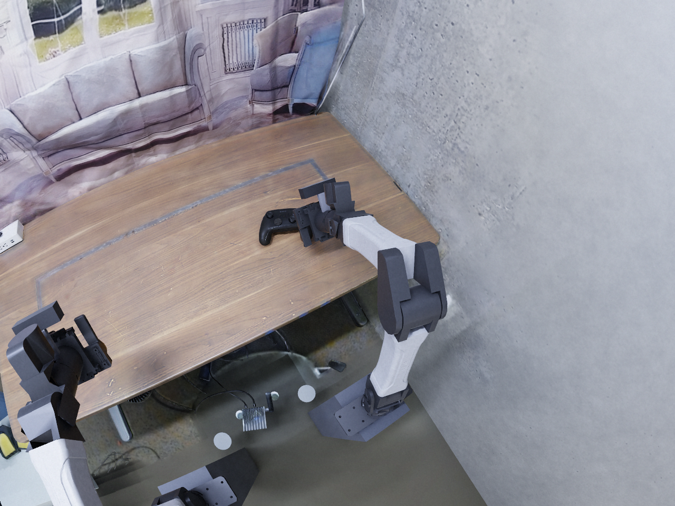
Work out how far the black controller at pixel (272,222) is from the camera's viewpoint.

910 millimetres

Compute the depth of the white box at pixel (10,233) in camera coordinates.

712 millimetres

How much farther into the scene does the spot at (51,27) lie than the spot at (42,471)?

253 millimetres

How far does the spot at (600,207) lie from the point of view of this shot?

533 millimetres

In the actual world, the black controller at pixel (272,222) is how far from the white box at pixel (10,233)?

963 millimetres

